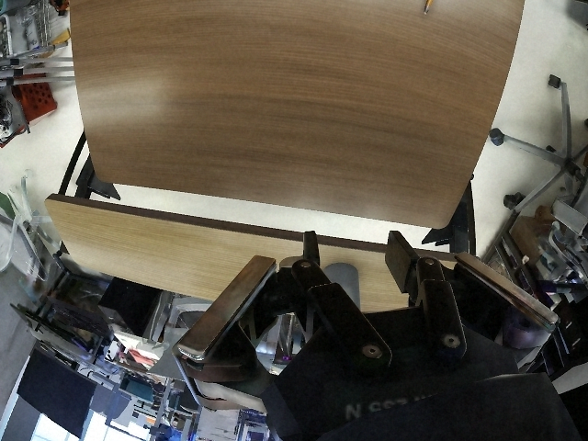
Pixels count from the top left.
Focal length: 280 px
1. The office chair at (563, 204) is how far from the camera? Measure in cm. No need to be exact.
57 centimeters.
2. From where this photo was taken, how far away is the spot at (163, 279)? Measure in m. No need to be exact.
0.37 meters.
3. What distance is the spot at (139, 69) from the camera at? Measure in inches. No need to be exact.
12 inches.
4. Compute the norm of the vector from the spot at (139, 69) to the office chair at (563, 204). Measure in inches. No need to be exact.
43 inches.
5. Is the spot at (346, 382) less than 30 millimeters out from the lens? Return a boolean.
False
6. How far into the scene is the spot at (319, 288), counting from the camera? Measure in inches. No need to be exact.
4 inches.
